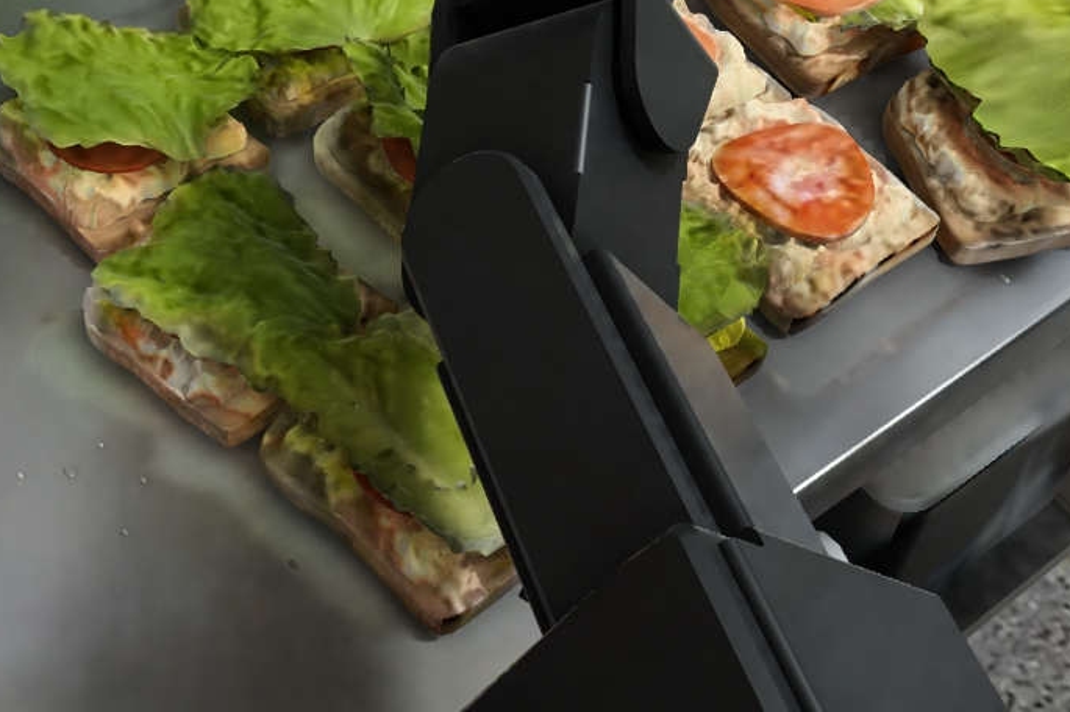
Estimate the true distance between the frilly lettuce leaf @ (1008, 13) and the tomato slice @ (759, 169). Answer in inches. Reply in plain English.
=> In the real scene, the frilly lettuce leaf @ (1008, 13) and the tomato slice @ (759, 169) are separated by 4.9 in, point to point.
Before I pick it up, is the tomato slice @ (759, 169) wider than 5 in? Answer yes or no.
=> No.
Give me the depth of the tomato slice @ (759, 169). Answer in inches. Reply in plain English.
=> The camera depth at the tomato slice @ (759, 169) is 27.7 in.
